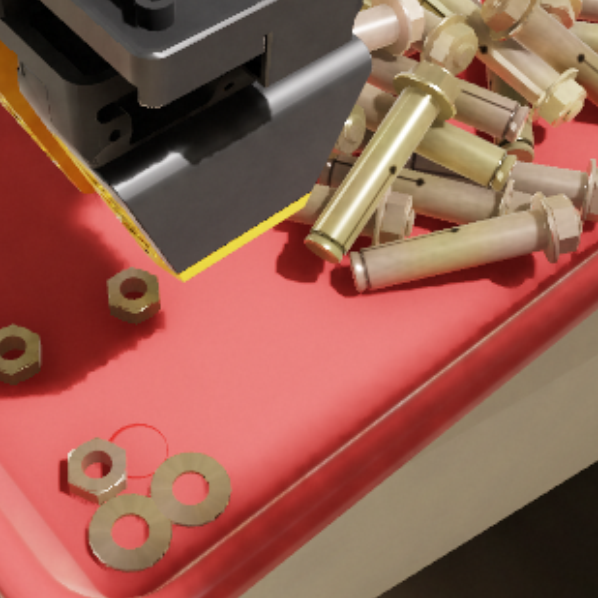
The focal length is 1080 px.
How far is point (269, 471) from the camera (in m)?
0.259
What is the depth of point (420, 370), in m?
0.277
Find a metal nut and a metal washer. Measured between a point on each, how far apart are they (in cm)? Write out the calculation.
Metal nut: at (148, 310), depth ~ 28.2 cm
Metal washer: at (169, 469), depth ~ 25.7 cm
Difference in the image plane ~ 3.8 cm
Depth difference = 28.2 - 25.7 = 2.5 cm
Total distance = sqrt(difference in the image plane**2 + depth difference**2) = sqrt(3.8**2 + 2.5**2) = 4.5 cm
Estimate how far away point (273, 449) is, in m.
0.263
